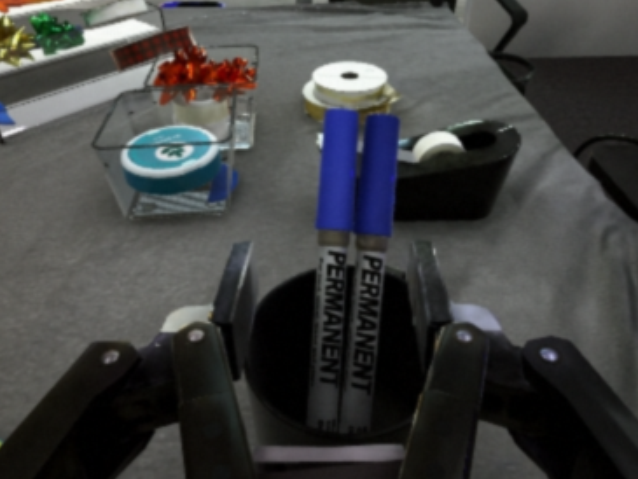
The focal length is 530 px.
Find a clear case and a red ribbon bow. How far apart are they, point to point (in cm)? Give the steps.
Clear case: pixel (133, 118), depth ≈ 46.7 cm
Red ribbon bow: pixel (186, 76), depth ≈ 48.1 cm
Gap across the image ≈ 5.8 cm
Depth gap = 48.1 - 46.7 = 1.4 cm
Straight-line distance = √(gap across the image² + depth gap²) = √(5.8² + 1.4²) = 6.0 cm
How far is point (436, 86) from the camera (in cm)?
65.8
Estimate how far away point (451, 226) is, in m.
0.429
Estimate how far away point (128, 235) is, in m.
0.417
